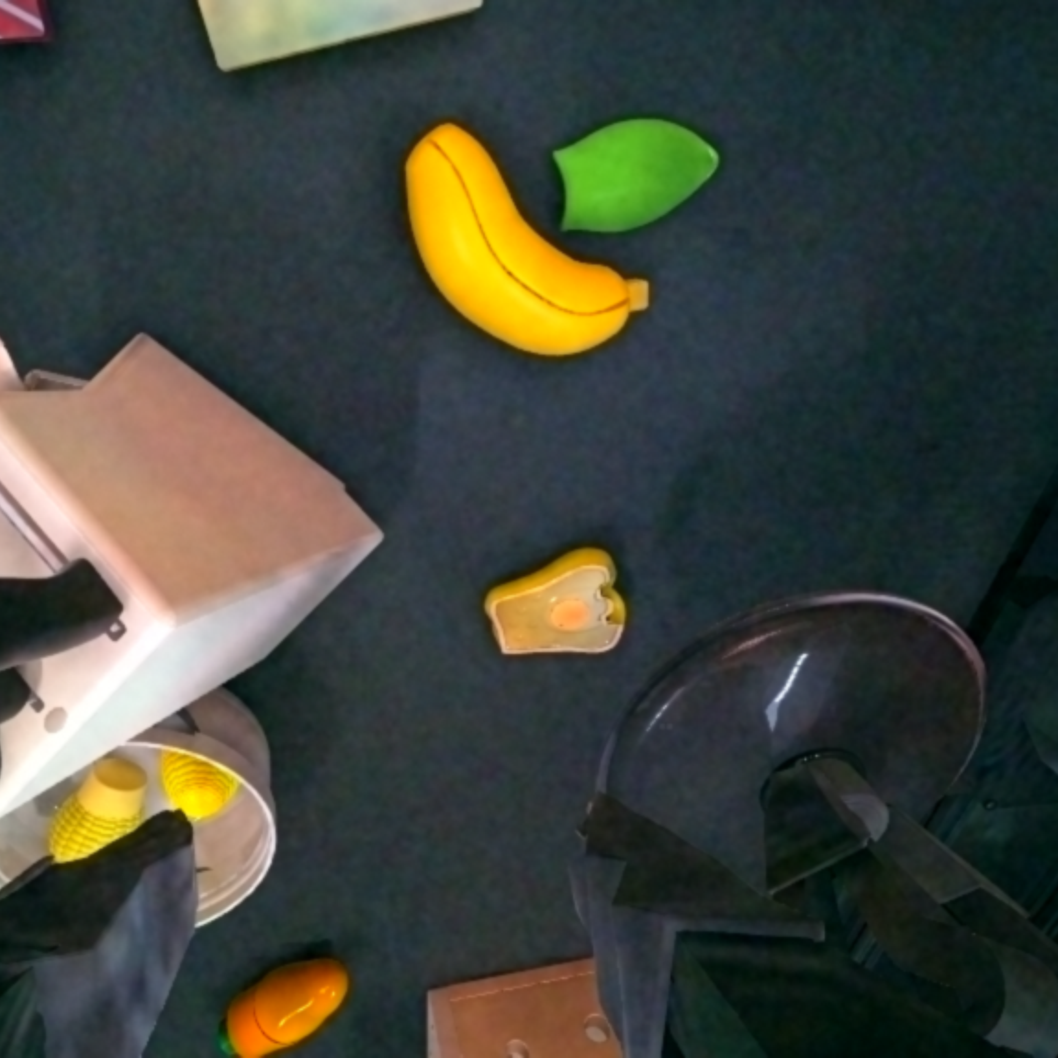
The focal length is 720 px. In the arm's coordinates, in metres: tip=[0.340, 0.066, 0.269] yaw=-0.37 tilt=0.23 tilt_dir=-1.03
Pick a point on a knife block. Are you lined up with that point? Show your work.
Knife block: at (166, 539)
Going straight down, the gripper lands at: (319, 359)
Offset right in the image ≈ -0.039 m
Offset up in the image ≈ -0.005 m
Image right, in the arm's axes = (cos(yaw), sin(yaw)) = (cos(-0.37), sin(-0.37)) = (0.932, -0.362)
Image up, in the arm's axes = (-sin(yaw), cos(yaw)) = (0.362, 0.932)
Move = offset right × image right + offset up × image up = -0.039 × (0.932, -0.362) + (-0.005) × (0.362, 0.932) = (-0.038, 0.009) m
Target = tip + move = (0.340, 0.066) + (-0.038, 0.009) = (0.302, 0.075) m
Length of the move = √((-0.038)² + 0.009²) = 0.039 m
Lined up (within 0.02 m)? 0.039 ≥ 0.02, so no
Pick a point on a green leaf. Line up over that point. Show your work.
Green leaf: at (634, 155)
Going straight down, the gripper lands at: (319, 359)
Offset right in the image ≈ 0.107 m
Offset up in the image ≈ 0.065 m
Image right, in the arm's axes = (cos(yaw), sin(yaw)) = (cos(-0.37), sin(-0.37)) = (0.932, -0.362)
Image up, in the arm's axes = (-sin(yaw), cos(yaw)) = (0.362, 0.932)
Move = offset right × image right + offset up × image up = 0.107 × (0.932, -0.362) + 0.065 × (0.362, 0.932) = (0.123, 0.022) m
Target = tip + move = (0.340, 0.066) + (0.123, 0.022) = (0.463, 0.088) m
Length of the move = √(0.123² + 0.022²) = 0.125 m
Already lined up (within 0.02 m)? 0.125 ≥ 0.02, so no
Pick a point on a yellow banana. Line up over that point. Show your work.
Yellow banana: at (487, 287)
Going straight down, the gripper lands at: (319, 359)
Offset right in the image ≈ 0.053 m
Offset up in the image ≈ 0.030 m
Image right, in the arm's axes = (cos(yaw), sin(yaw)) = (cos(-0.37), sin(-0.37)) = (0.932, -0.362)
Image up, in the arm's axes = (-sin(yaw), cos(yaw)) = (0.362, 0.932)
Move = offset right × image right + offset up × image up = 0.053 × (0.932, -0.362) + 0.030 × (0.362, 0.932) = (0.060, 0.009) m
Target = tip + move = (0.340, 0.066) + (0.060, 0.009) = (0.400, 0.075) m
Length of the move = √(0.060² + 0.009²) = 0.061 m
Already lined up (within 0.02 m)? 0.061 ≥ 0.02, so no
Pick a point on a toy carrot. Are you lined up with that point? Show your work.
Toy carrot: at (236, 1036)
Going straight down, the gripper lands at: (319, 359)
Offset right in the image ≈ -0.080 m
Offset up in the image ≈ -0.373 m
Image right, in the arm's axes = (cos(yaw), sin(yaw)) = (cos(-0.37), sin(-0.37)) = (0.932, -0.362)
Image up, in the arm's axes = (-sin(yaw), cos(yaw)) = (0.362, 0.932)
Move = offset right × image right + offset up × image up = -0.080 × (0.932, -0.362) + (-0.373) × (0.362, 0.932) = (-0.210, -0.319) m
Target = tip + move = (0.340, 0.066) + (-0.210, -0.319) = (0.130, -0.253) m
Length of the move = √((-0.210)² + (-0.319)²) = 0.382 m
Lined up (within 0.02 m)? 0.382 ≥ 0.02, so no
